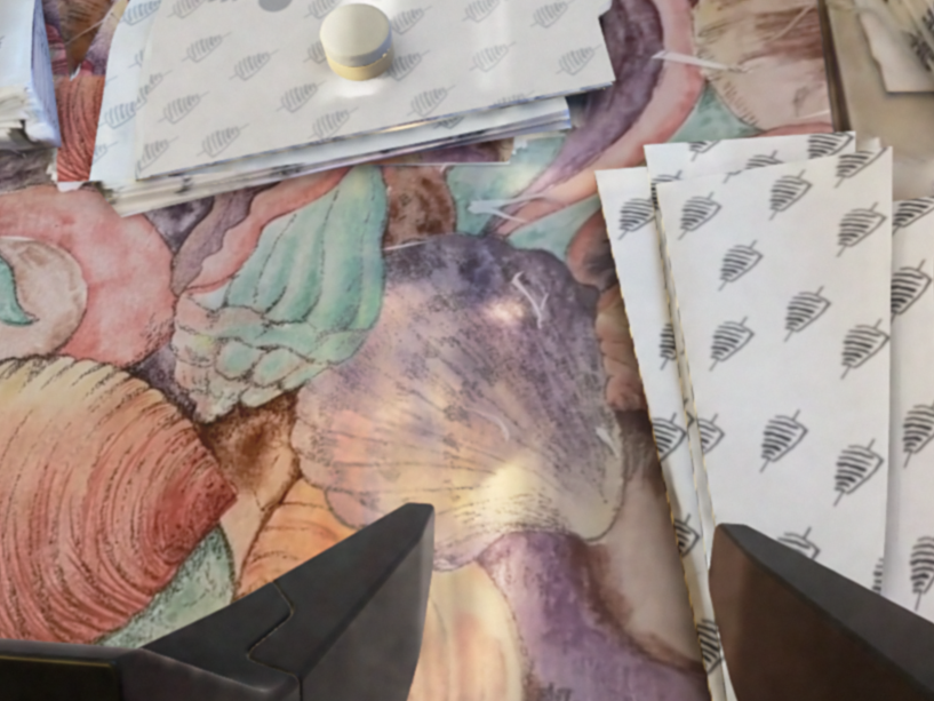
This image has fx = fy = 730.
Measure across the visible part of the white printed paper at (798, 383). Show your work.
True span ≈ 8.3 cm
Opposite edges: (692, 401), (889, 369)
Apparent span = √((889 − 692)² + (401 − 369)²) = 200 px
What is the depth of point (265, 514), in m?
0.342
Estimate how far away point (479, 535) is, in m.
0.334
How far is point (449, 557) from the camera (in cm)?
33.1
